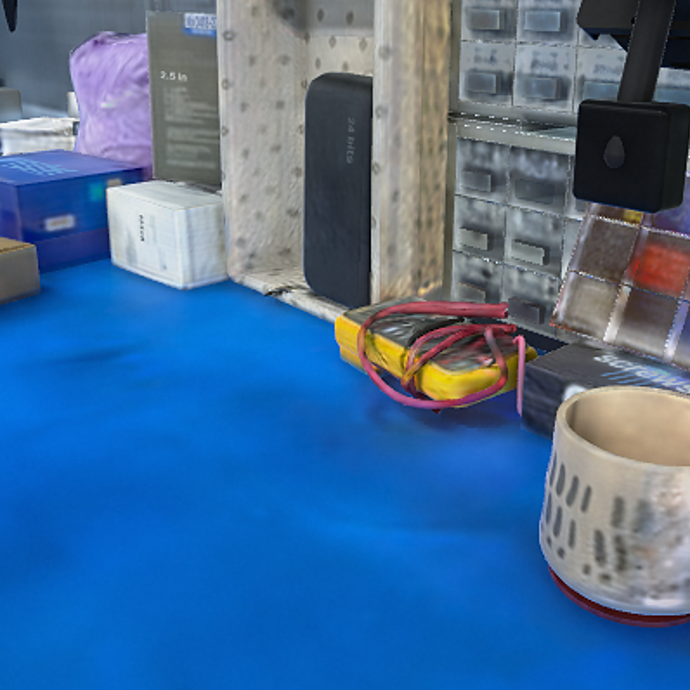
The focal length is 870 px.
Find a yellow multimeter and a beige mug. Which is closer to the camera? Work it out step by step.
Yellow multimeter: pixel (458, 382), depth: about 60.5 cm
Beige mug: pixel (678, 531), depth: about 39.7 cm
Comparison: 39.7 < 60.5
Closer: beige mug
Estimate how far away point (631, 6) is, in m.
0.37
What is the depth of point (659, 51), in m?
0.34
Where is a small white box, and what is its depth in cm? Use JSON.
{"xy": [162, 229], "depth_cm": 90.8}
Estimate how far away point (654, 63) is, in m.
0.34
